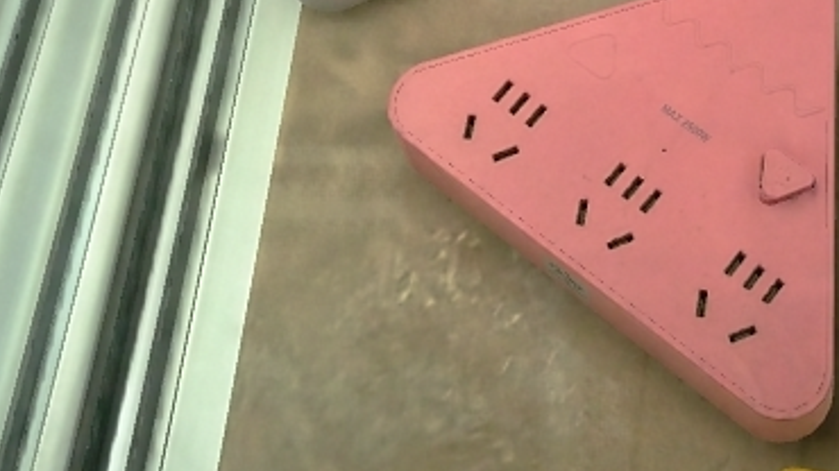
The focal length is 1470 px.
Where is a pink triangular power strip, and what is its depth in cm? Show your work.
Position in the image: (681, 148)
Edge pixels: (447, 196), (834, 199)
Span in pixels = √((834 - 447)² + (199 - 196)²) = 387 px
True span ≈ 11.3 cm
Depth = focal length · true span / span in pixels = 1470 · 11.3 / 387 = 42.9 cm
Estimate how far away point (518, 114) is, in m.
0.424
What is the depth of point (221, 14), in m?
0.499
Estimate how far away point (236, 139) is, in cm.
47.4
